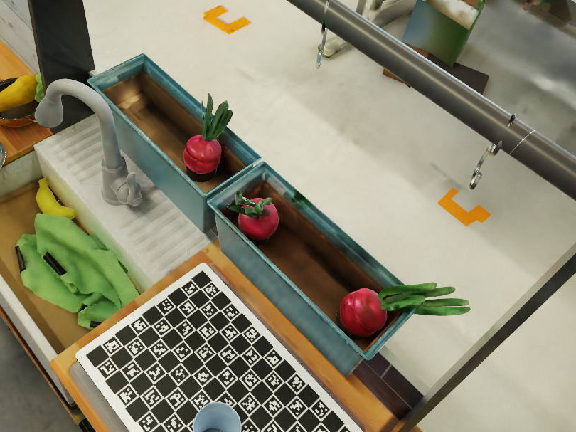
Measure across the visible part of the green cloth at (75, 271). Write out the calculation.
True size: about 11.9 cm
Endpoints: (53, 303), (98, 239)
Size in pixels = sqrt((98 - 53)^2 + (303 - 239)^2) = 78 px
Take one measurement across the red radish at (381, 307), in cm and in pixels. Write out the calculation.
True size: about 13.0 cm
Endpoints: (340, 317), (454, 291)
Size in pixels = sqrt((454 - 340)^2 + (317 - 291)^2) = 117 px
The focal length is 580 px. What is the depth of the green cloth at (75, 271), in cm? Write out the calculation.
Distance = focal length * true size / size in pixels = 580 * 11.9 / 78 = 88.5 cm
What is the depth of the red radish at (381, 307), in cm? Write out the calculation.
Distance = focal length * true size / size in pixels = 580 * 13.0 / 117 = 64.4 cm
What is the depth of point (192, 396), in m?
0.67
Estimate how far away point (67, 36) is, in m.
0.85
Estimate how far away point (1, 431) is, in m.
1.17
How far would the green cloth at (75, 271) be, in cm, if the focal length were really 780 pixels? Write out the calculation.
Distance = focal length * true size / size in pixels = 780 * 11.9 / 78 = 119.0 cm
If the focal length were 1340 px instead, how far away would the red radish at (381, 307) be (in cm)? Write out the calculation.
Distance = focal length * true size / size in pixels = 1340 * 13.0 / 117 = 148.9 cm
